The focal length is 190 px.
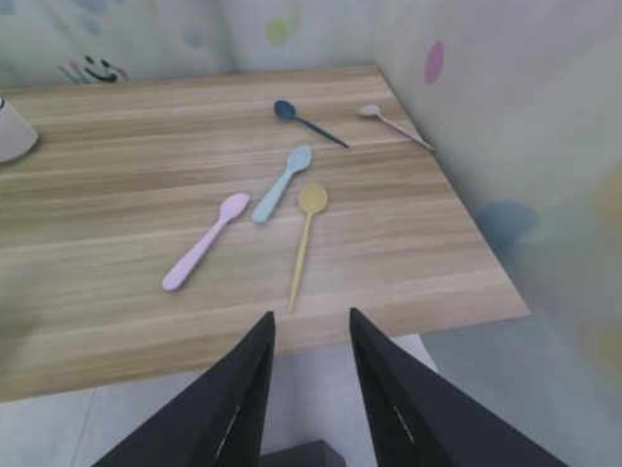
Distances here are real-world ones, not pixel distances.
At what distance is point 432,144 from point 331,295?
0.319 m

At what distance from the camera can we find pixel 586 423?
0.596 feet

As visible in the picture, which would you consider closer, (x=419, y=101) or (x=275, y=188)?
(x=275, y=188)

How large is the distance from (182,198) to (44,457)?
1185mm

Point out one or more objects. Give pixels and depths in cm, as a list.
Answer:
- yellow spoon (311,202): 28.1 cm
- pink spoon (184,264): 23.1 cm
- dark teal spoon (279,108): 38.6 cm
- mint green spoon (262,212): 26.5 cm
- light grey spoon (365,112): 37.6 cm

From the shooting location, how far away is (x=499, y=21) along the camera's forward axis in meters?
0.213

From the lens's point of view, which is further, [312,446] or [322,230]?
[312,446]

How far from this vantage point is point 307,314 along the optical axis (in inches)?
8.28

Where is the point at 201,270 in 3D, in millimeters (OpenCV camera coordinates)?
(-133, 46, 237)

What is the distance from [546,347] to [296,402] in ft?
2.678

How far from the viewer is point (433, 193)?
0.291m

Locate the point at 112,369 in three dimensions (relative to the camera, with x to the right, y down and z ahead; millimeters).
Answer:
(-193, 133, 189)

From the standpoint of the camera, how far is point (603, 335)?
16.3cm

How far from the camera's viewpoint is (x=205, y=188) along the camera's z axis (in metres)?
0.301

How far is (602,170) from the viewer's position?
0.504ft

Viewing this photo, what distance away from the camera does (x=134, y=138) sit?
36.2cm

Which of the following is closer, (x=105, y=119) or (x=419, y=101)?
(x=419, y=101)

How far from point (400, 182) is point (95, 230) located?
17.37 inches
